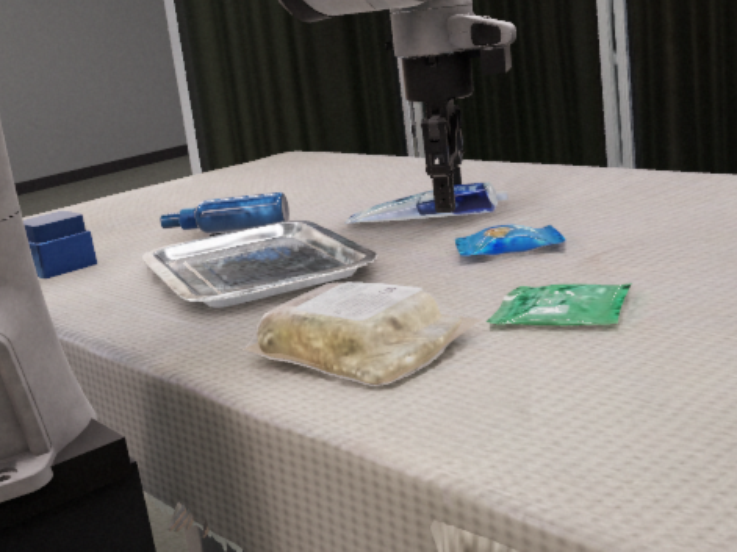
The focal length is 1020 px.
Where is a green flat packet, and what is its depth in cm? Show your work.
Pixel: (556, 310)
Edges: (501, 304), (622, 304)
Size in pixels = 622 - 501 = 121 px
Actual size: about 9.6 cm
Distance from the camera = focal length * actual size / size in pixels = 1020 * 9.6 / 121 = 80.9 cm
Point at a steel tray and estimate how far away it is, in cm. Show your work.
Pixel: (269, 268)
Edges: (164, 282), (354, 242)
Size in pixels = sqrt((354 - 164)^2 + (282 - 242)^2) = 194 px
Actual size: about 19.1 cm
Distance from the camera = focal length * actual size / size in pixels = 1020 * 19.1 / 194 = 100.4 cm
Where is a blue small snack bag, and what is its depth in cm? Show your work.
Pixel: (507, 243)
Edges: (455, 243), (561, 234)
Size in pixels = sqrt((561 - 455)^2 + (243 - 234)^2) = 106 px
Actual size: about 10.2 cm
Distance from the camera = focal length * actual size / size in pixels = 1020 * 10.2 / 106 = 98.2 cm
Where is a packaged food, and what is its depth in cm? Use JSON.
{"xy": [315, 333], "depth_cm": 71.1}
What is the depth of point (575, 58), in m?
1.68
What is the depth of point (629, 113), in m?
1.61
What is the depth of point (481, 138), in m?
1.90
